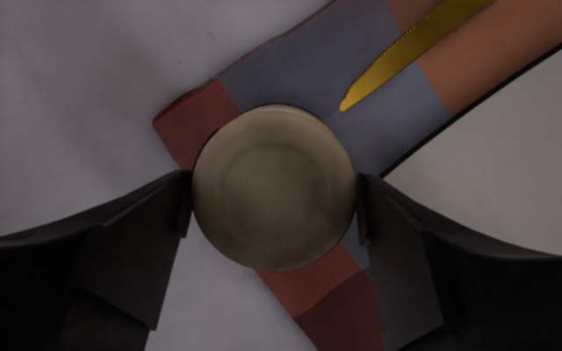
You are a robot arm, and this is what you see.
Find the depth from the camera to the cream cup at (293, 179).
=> Approximately 13.9cm.
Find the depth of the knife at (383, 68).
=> Approximately 21.4cm.
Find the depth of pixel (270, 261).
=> Approximately 14.3cm.
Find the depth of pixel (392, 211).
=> Approximately 10.5cm.
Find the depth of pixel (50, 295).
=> Approximately 7.2cm.
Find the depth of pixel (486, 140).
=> Approximately 21.1cm.
